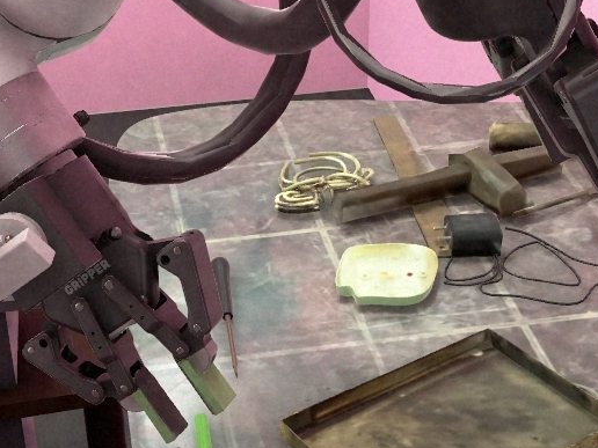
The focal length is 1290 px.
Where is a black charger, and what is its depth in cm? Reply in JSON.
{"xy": [462, 242], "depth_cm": 124.3}
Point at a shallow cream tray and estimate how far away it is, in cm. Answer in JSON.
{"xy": [392, 276], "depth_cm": 123.0}
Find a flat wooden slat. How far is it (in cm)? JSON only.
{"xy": [403, 151], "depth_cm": 144.7}
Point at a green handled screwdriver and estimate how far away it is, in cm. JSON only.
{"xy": [206, 440], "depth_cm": 102.2}
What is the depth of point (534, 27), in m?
0.47
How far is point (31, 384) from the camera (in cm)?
132.6
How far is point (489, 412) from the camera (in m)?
1.05
